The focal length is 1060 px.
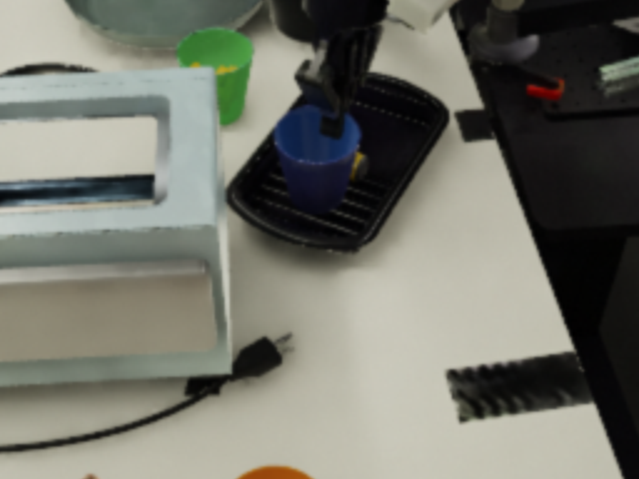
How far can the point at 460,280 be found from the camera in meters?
0.960

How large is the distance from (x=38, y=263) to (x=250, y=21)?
1.889ft

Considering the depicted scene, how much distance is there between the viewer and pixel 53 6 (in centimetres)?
124.9

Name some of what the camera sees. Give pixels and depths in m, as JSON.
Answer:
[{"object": "blue cup", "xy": [315, 175], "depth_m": 0.934}]

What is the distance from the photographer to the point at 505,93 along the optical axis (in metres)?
1.210

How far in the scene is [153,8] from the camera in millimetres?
1235

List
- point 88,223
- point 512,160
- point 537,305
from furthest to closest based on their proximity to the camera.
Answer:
1. point 512,160
2. point 537,305
3. point 88,223

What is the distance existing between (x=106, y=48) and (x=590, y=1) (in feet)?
2.062

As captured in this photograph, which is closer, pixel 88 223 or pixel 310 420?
pixel 88 223

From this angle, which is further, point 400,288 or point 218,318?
point 400,288

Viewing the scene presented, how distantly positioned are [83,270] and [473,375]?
34.2 centimetres

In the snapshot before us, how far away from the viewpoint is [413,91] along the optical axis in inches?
43.13

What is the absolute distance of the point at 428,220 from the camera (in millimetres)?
1011

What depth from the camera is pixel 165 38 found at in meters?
1.147

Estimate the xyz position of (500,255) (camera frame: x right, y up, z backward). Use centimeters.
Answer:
(16.6, -1.5, -98.1)

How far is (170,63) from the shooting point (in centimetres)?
117.4

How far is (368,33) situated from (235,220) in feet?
0.722

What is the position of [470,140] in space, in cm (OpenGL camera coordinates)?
(15.5, 10.1, -108.9)
